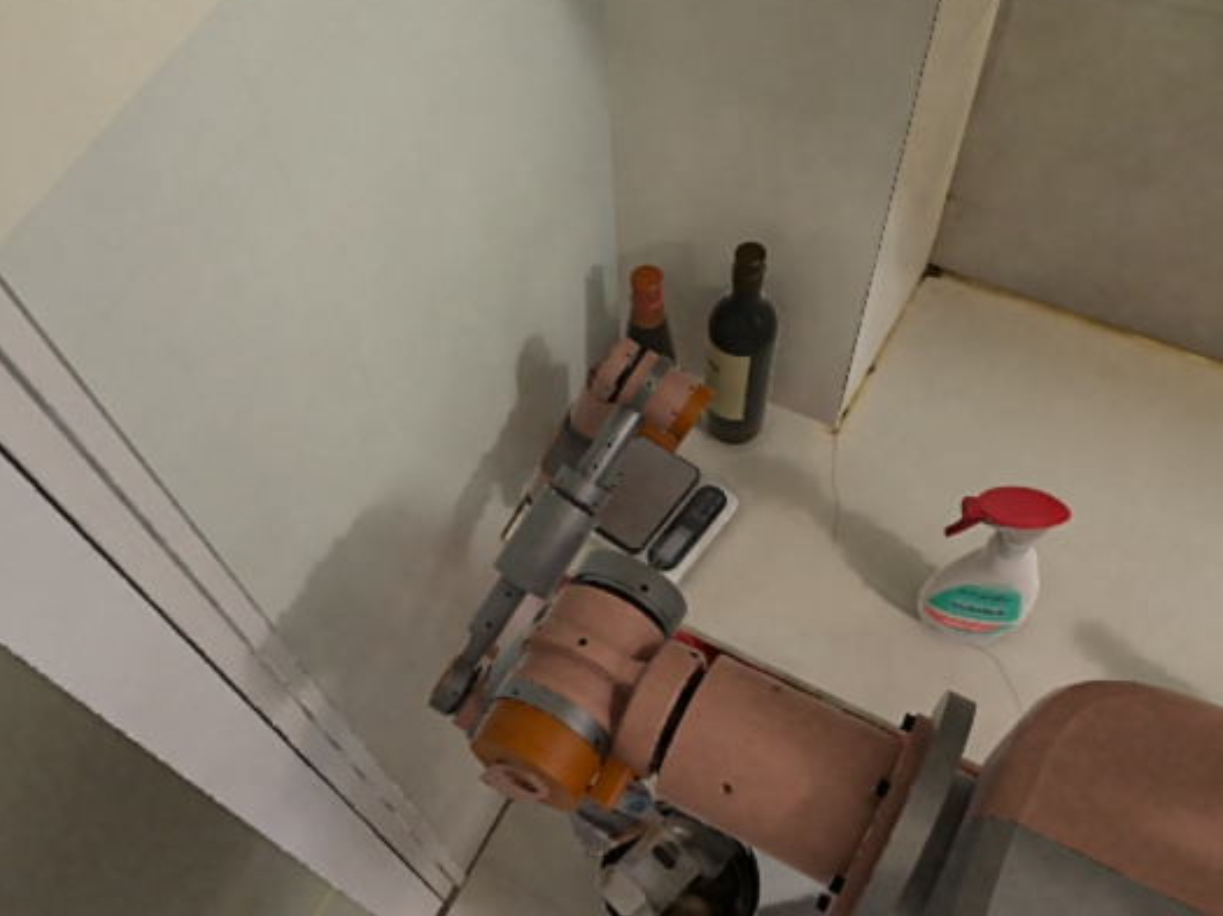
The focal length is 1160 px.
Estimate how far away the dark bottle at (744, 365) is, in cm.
121.3
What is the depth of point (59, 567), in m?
0.686
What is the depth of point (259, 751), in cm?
102.8
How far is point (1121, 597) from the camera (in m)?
1.196
